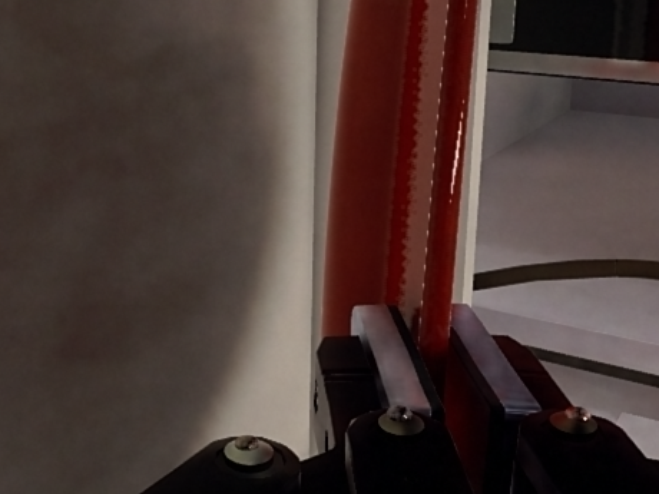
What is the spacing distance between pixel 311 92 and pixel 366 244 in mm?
288

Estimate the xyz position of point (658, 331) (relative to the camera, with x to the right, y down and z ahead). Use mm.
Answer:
(158, 40, 531)

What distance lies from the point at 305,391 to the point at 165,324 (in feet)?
0.46

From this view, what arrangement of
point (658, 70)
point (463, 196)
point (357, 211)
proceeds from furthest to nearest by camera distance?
point (658, 70) → point (463, 196) → point (357, 211)

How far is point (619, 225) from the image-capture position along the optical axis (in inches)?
27.49

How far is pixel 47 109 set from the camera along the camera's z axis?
30.7 centimetres

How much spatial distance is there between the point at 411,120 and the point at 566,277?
12.69 inches

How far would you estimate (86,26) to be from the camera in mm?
316

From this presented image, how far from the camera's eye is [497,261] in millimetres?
621

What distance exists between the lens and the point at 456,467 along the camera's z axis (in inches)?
4.56

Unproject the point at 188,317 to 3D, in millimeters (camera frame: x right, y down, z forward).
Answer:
(-56, 28, 402)

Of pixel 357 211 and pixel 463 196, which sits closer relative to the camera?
pixel 357 211

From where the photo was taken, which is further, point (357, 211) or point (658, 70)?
point (658, 70)

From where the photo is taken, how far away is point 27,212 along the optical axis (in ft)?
1.01

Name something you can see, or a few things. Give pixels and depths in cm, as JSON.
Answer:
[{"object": "red plate", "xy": [430, 75], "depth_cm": 16.0}]

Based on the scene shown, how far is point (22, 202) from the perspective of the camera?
11.98 inches

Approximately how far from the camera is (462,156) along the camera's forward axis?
14.4cm
